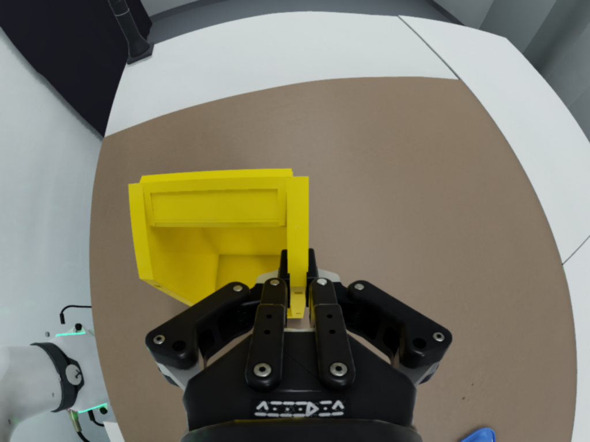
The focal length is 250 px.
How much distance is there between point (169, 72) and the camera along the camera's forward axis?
0.425m

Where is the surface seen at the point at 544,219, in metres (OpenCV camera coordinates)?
(0.488, -0.003, 0.326)

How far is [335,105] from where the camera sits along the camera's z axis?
383mm

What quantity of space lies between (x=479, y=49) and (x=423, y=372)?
37.11 inches

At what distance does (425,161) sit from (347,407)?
378mm

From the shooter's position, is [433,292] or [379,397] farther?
[433,292]

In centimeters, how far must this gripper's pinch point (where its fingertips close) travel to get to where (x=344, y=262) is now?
14.0

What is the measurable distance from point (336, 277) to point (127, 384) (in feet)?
1.067

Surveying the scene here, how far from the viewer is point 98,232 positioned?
30.6cm

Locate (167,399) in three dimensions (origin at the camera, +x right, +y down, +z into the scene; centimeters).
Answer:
(-16.1, 22.5, 23.7)

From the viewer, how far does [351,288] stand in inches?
4.75

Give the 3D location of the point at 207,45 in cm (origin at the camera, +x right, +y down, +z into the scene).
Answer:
(-19.7, -39.7, 45.5)

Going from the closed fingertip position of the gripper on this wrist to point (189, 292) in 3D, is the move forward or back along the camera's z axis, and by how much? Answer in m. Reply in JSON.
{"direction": "forward", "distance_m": 0.025}

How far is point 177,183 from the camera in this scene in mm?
132

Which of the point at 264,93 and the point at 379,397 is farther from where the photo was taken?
the point at 264,93

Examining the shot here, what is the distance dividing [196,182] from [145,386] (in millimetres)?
294

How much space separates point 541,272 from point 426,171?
29.1cm

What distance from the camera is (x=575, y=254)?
0.295 metres

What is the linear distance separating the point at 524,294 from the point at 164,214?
484 millimetres

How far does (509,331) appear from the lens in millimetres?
261

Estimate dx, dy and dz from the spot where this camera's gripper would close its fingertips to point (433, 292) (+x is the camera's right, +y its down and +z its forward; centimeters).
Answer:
(17.7, 6.4, 11.3)

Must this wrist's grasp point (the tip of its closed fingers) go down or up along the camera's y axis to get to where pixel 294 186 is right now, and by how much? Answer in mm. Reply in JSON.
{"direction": "up", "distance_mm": 46}

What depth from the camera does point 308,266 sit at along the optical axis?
0.477 ft

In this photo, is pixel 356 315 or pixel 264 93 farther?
pixel 264 93

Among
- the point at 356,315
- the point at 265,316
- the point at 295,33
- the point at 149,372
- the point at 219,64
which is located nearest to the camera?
the point at 265,316

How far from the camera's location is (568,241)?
30.5 cm

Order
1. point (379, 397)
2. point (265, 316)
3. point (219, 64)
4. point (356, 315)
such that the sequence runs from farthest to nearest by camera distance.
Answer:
1. point (219, 64)
2. point (356, 315)
3. point (265, 316)
4. point (379, 397)
